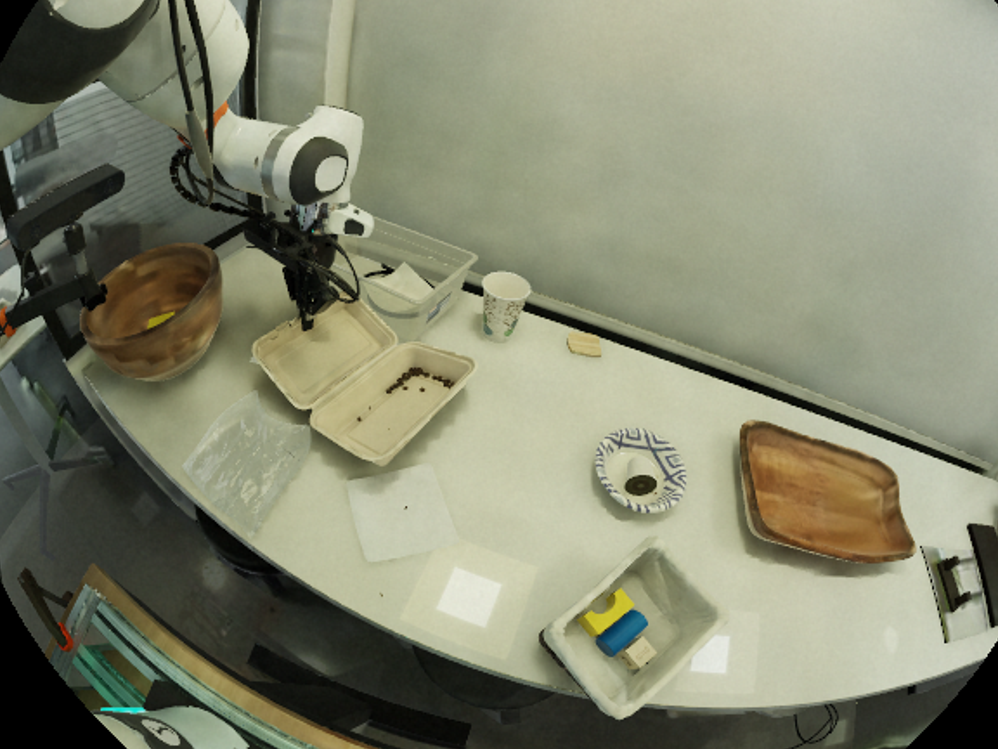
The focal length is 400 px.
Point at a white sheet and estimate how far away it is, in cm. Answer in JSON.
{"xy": [388, 510], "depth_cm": 46.3}
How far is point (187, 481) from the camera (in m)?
0.401
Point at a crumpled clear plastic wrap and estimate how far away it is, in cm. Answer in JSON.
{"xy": [264, 453], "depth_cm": 44.7}
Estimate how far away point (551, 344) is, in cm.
78.5
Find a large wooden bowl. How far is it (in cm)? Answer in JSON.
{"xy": [198, 280], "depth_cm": 61.2}
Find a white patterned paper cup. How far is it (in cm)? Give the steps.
Position in the image: (498, 292)
Opposite edges: (505, 272), (505, 341)
Size in pixels = 341 − 272 = 69 px
True size ≈ 13.0 cm
Depth = focal length × true size / size in pixels = 400 × 13.0 / 69 = 75.4 cm
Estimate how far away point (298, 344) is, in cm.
59.1
